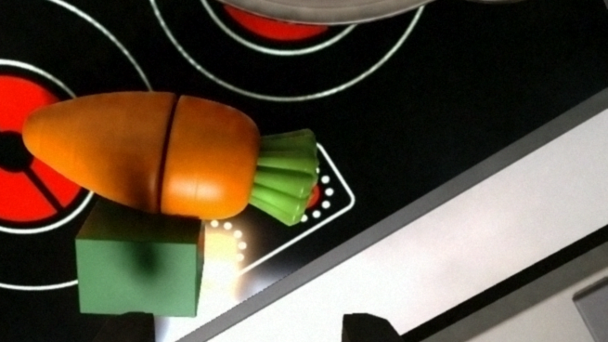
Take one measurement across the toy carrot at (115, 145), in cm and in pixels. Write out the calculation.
Real span ≈ 4.6 cm
Opposite edges: (22, 129), (167, 154)
Span in pixels = sqrt((167 - 22)^2 + (154 - 129)^2) = 147 px
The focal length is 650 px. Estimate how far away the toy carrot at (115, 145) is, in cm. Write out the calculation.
Depth = focal length * real span / span in pixels = 650 * 4.6 / 147 = 20.3 cm
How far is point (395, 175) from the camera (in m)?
0.227
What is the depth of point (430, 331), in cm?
90.7
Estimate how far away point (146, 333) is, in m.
0.165
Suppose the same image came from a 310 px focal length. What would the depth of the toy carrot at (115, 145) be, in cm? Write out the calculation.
Depth = focal length * real span / span in pixels = 310 * 4.6 / 147 = 9.7 cm
